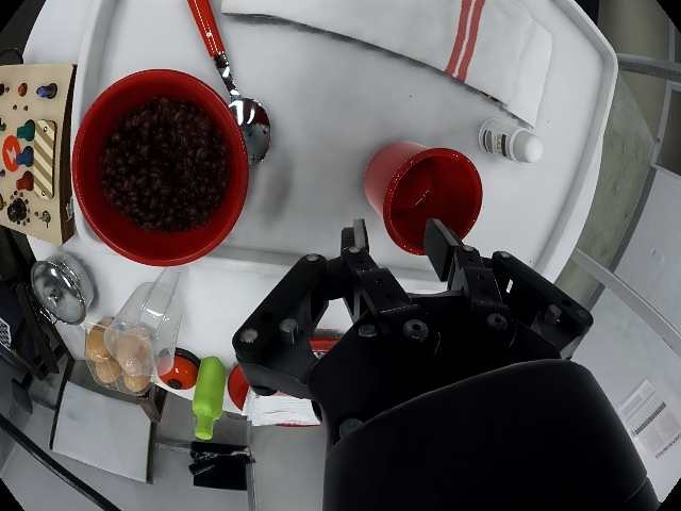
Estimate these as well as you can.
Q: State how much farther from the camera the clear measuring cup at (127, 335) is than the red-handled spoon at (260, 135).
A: Just about 34 mm.
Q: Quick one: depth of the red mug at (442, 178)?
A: That's 263 mm.
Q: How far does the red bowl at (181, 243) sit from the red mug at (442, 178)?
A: Straight line: 257 mm.
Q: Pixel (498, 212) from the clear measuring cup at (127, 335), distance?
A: They're about 487 mm apart.
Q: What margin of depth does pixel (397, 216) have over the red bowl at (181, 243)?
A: Pixel (397, 216) is 65 mm farther back.
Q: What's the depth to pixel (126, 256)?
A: 198 mm or so.
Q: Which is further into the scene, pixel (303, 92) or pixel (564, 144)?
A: The farther one is pixel (564, 144).
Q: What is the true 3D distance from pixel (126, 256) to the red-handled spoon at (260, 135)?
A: roughly 161 mm
